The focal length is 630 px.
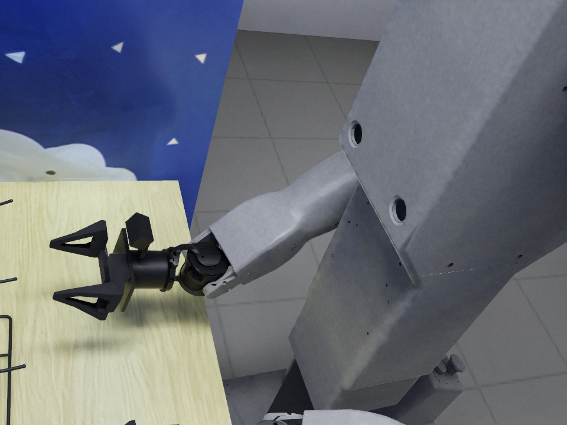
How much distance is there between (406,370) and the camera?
0.95m

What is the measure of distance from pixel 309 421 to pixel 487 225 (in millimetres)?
306

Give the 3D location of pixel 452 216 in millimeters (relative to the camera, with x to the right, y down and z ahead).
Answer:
(173, 5, 649)

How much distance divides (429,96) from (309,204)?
37.9 centimetres

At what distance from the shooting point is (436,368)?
4.088 ft

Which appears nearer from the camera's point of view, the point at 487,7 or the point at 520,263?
the point at 487,7

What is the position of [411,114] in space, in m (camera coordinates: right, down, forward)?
(0.128, -0.099, 0.634)

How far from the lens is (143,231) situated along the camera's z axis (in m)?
0.85

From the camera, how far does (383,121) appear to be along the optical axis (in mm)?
683

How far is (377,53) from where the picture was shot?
68.3cm

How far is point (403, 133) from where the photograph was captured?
65.0 cm

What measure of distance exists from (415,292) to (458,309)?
0.11 m

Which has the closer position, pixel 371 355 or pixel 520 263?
pixel 520 263

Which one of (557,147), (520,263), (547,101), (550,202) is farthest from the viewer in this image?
(520,263)

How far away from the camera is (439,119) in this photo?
593mm

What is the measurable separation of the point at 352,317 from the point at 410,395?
1.459ft

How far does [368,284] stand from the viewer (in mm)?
853
